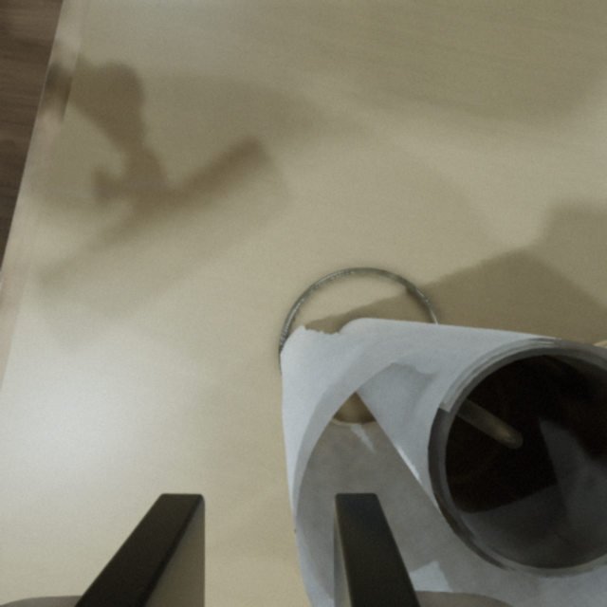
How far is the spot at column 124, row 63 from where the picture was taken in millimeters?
389

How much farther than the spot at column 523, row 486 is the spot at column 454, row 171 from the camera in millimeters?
253

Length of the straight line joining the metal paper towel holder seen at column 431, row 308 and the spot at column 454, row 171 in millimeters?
108

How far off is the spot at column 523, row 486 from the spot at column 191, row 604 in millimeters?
96

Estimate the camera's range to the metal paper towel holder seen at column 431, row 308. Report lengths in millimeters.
378

